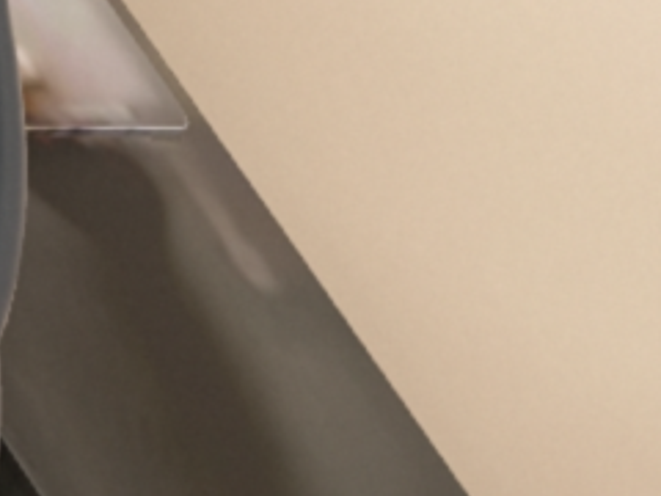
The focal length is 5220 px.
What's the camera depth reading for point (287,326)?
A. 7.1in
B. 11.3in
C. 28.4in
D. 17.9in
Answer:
D. 17.9in
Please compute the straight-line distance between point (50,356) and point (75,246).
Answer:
0.8in
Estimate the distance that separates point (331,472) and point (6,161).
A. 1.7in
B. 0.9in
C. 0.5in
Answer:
A. 1.7in
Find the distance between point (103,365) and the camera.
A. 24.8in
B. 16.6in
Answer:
B. 16.6in
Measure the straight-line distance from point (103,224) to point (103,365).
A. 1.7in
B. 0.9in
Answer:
B. 0.9in
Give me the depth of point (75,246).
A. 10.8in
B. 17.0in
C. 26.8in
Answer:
B. 17.0in
